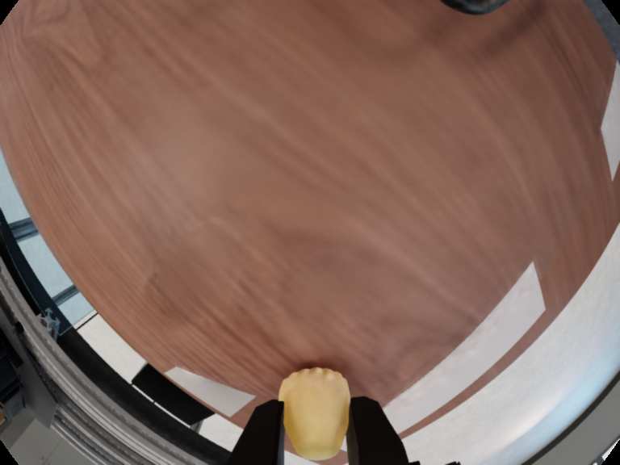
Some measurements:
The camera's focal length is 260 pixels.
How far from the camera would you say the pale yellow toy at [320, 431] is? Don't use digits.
three inches
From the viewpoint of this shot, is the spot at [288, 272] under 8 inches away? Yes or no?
yes
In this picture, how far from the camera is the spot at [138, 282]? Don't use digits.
four inches
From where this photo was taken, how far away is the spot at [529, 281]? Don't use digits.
four inches
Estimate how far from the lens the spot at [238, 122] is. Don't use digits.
three inches
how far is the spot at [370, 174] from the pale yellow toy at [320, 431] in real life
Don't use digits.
four inches
